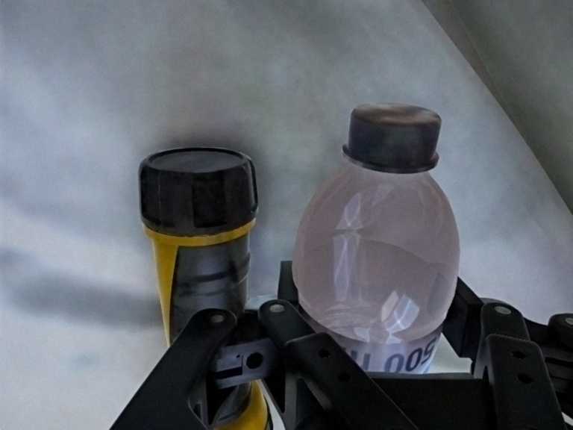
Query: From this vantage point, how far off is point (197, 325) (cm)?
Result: Around 10.7 cm
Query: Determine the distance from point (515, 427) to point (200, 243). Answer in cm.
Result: Around 11.3 cm
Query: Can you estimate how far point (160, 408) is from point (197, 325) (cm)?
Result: Around 3.0 cm
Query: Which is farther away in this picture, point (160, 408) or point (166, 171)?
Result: Point (166, 171)
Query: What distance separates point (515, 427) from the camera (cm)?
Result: Around 7.0 cm
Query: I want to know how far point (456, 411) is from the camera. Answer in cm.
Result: Around 8.2 cm
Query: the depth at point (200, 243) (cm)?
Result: Around 14.7 cm
